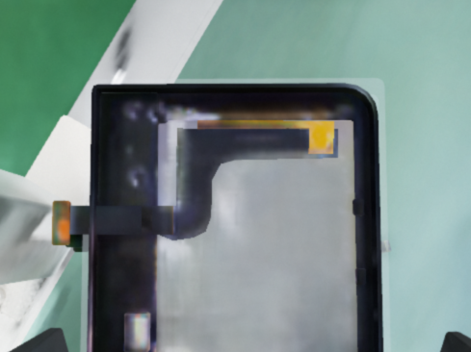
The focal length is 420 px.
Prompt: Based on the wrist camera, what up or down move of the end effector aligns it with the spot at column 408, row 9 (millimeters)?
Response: 75 up

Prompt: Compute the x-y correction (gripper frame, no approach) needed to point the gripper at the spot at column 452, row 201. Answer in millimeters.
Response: 128 to the right / 31 down

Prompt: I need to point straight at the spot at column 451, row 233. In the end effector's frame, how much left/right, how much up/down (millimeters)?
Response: 127 to the right / 48 down

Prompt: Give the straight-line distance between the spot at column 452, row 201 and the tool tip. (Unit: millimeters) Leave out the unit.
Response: 208

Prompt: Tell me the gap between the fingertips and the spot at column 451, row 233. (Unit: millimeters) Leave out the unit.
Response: 203

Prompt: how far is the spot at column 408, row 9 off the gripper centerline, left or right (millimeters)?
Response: 102 to the right

